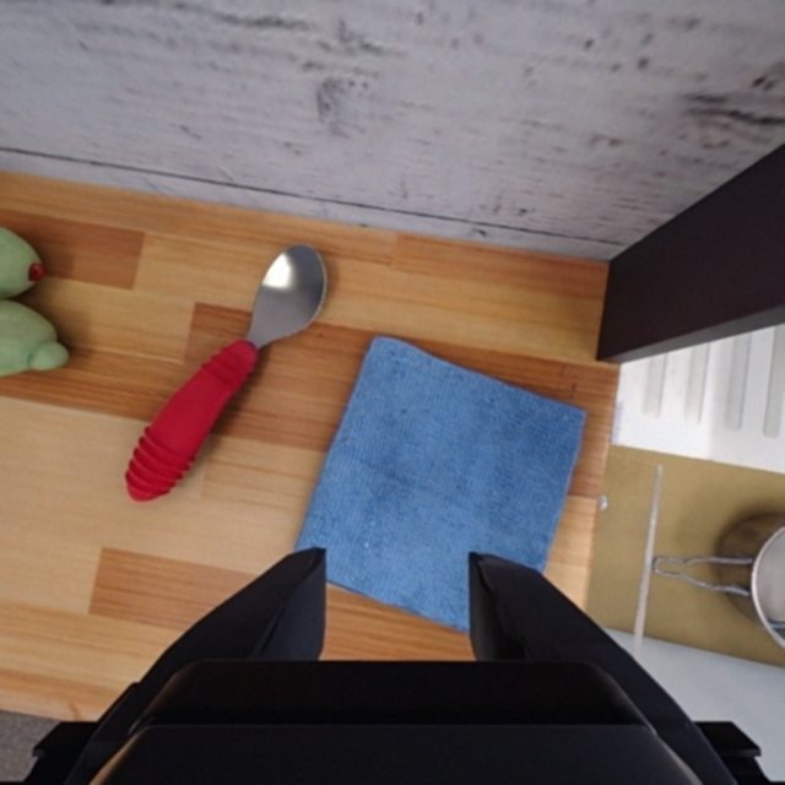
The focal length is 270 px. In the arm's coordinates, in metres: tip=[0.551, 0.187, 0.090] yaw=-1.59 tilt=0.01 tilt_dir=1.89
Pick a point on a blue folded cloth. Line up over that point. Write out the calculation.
Blue folded cloth: pixel (393, 499)
Where the gripper would land: (396, 524)
Gap right in the image ≈ -0.001 m
Gap up in the image ≈ 0.010 m
Image right, in the arm's axes = (cos(yaw), sin(yaw)) = (cos(-1.59), sin(-1.59)) = (-0.019, -1.000)
Image up, in the arm's axes = (-sin(yaw), cos(yaw)) = (1.000, -0.019)
Move = gap right × image right + gap up × image up = -0.001 × (-0.019, -1.000) + 0.010 × (1.000, -0.019) = (0.010, 0.001) m
Target = tip + move = (0.551, 0.187) + (0.010, 0.001) = (0.561, 0.188) m
Length of the move = √(0.010² + 0.001²) = 0.010 m
Lined up before moving (within 0.02 m)? 0.010 < 0.02, so yes
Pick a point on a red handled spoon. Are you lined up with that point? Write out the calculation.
Red handled spoon: pixel (176, 432)
Where the gripper would land: (396, 524)
Gap right in the image ≈ -0.089 m
Gap up in the image ≈ 0.040 m
Image right, in the arm's axes = (cos(yaw), sin(yaw)) = (cos(-1.59), sin(-1.59)) = (-0.019, -1.000)
Image up, in the arm's axes = (-sin(yaw), cos(yaw)) = (1.000, -0.019)
Move = gap right × image right + gap up × image up = -0.089 × (-0.019, -1.000) + 0.040 × (1.000, -0.019) = (0.042, 0.088) m
Target = tip + move = (0.551, 0.187) + (0.042, 0.088) = (0.593, 0.275) m
Length of the move = √(0.042² + 0.088²) = 0.098 m
Lined up (within 0.02 m)? 0.098 ≥ 0.02, so no
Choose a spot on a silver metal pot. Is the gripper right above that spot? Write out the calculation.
Silver metal pot: pixel (763, 545)
Where the gripper would land: (396, 524)
Gap right in the image ≈ 0.250 m
Gap up in the image ≈ -0.045 m
Image right, in the arm's axes = (cos(yaw), sin(yaw)) = (cos(-1.59), sin(-1.59)) = (-0.019, -1.000)
Image up, in the arm's axes = (-sin(yaw), cos(yaw)) = (1.000, -0.019)
Move = gap right × image right + gap up × image up = 0.250 × (-0.019, -1.000) + (-0.045) × (1.000, -0.019) = (-0.050, -0.249) m
Target = tip + move = (0.551, 0.187) + (-0.050, -0.249) = (0.501, -0.062) m
Length of the move = √((-0.050)² + (-0.249)²) = 0.254 m
Lined up (within 0.02 m)? 0.254 ≥ 0.02, so no
